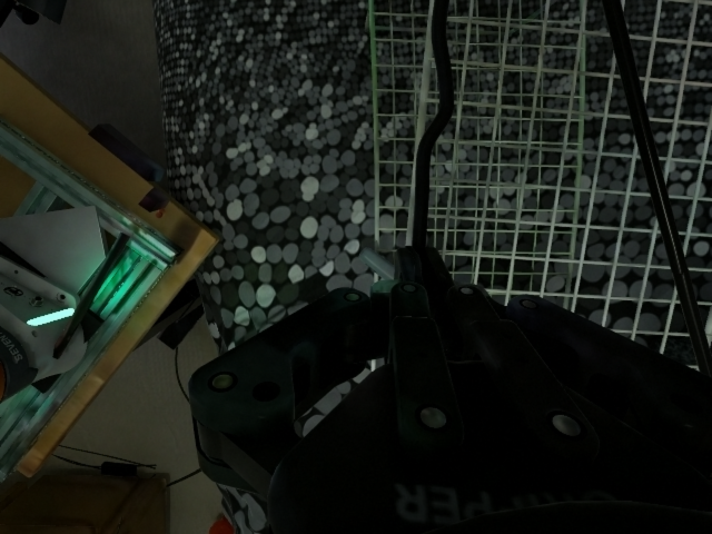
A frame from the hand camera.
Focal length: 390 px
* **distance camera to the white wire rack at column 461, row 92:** 274 mm
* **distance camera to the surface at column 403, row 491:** 67 mm
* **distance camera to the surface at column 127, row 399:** 1547 mm
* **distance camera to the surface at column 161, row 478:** 1540 mm
